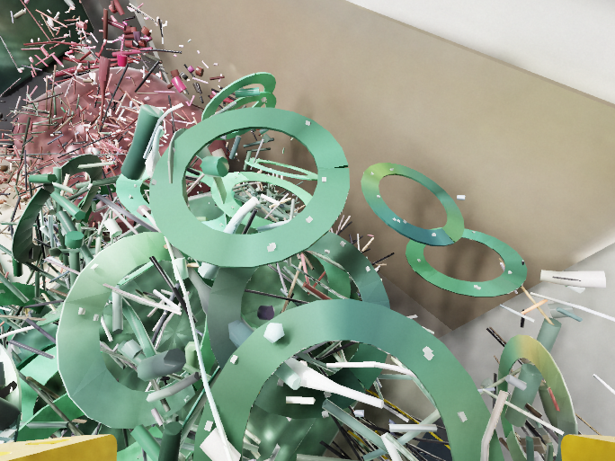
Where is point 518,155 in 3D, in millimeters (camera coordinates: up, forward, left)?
(42, 170, -117)

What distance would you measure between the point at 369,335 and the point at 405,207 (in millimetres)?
207

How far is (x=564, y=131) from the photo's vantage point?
0.148m

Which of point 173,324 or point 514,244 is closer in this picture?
point 173,324

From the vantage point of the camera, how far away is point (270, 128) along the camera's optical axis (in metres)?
0.116

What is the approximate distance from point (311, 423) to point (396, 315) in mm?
87

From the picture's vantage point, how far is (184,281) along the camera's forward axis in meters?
0.160

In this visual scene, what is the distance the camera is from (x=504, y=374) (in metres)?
0.165

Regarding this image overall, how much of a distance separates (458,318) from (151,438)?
305mm

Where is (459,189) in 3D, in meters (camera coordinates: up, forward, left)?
(0.029, 0.213, -0.106)

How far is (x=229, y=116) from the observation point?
0.119 meters

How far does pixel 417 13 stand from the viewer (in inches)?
6.53

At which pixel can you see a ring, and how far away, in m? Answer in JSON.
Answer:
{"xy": [319, 323], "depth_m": 0.080}

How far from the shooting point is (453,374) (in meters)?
0.073

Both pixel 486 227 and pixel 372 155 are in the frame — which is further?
pixel 372 155

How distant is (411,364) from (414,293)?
29.5 centimetres

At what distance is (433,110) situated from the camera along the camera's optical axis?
0.191 m

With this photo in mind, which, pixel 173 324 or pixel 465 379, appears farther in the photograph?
pixel 173 324
